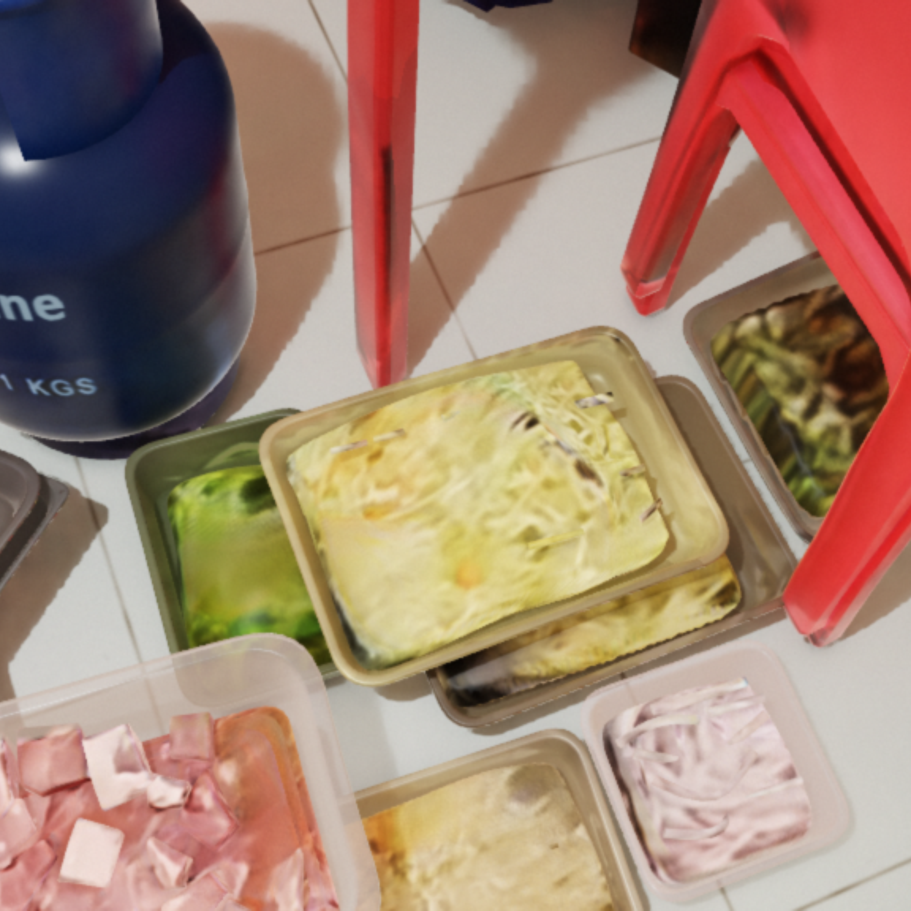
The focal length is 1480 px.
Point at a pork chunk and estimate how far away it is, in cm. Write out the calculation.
Location: (37, 775)
Opposite edges: (46, 737), (61, 792)
Apparent span = sqrt((61 - 46)**2 + (792 - 737)**2) = 57 px
True span ~ 4.3 cm
Distance from the camera = focal length * true span / apparent span = 1480 * 4.3 / 57 = 111.6 cm
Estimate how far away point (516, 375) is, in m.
1.325
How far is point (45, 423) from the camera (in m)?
1.272
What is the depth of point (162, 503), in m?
1.382
